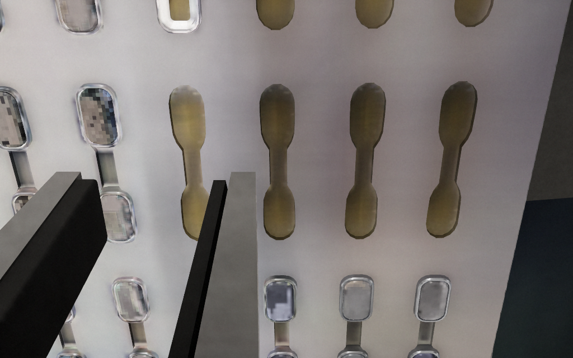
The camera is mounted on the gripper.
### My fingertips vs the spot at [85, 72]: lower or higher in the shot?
lower

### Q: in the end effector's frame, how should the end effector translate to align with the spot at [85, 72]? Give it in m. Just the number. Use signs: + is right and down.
[-0.022, -0.013]

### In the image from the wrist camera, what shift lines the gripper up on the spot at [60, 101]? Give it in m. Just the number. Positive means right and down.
[-0.029, -0.007]

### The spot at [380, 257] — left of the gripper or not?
no

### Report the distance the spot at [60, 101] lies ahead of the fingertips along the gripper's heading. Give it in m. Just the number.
0.036

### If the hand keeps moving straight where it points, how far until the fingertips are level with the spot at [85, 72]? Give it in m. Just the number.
0.036

